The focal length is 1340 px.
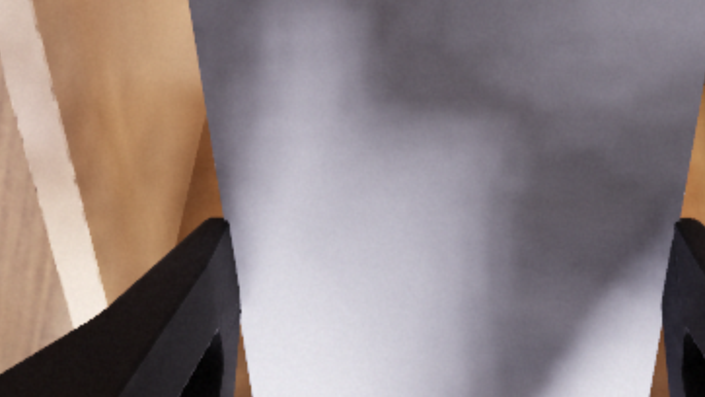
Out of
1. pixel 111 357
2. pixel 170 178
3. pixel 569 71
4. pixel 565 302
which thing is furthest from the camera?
pixel 170 178

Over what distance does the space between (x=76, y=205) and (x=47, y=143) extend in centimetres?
1.1

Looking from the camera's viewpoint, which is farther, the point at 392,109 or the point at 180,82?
the point at 180,82

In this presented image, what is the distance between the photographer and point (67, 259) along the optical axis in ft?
0.611

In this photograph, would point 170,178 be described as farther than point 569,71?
Yes

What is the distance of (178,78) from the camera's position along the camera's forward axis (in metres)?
0.240

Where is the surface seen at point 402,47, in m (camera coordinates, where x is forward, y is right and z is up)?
(0.141, 0.005, 0.016)

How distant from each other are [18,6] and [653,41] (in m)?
0.073

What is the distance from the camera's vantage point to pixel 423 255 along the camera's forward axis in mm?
164

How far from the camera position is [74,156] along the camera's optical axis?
0.578ft

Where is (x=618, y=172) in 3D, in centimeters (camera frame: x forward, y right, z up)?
(15.2, 3.0, 0.3)

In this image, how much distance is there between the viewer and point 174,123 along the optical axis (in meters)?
0.237

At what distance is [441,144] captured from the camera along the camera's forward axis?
151mm

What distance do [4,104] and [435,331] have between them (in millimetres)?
263

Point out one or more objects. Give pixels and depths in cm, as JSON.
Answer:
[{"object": "white card", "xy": [519, 164], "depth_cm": 15.2}]

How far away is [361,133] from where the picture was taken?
150 millimetres

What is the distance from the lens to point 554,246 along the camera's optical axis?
0.530 feet
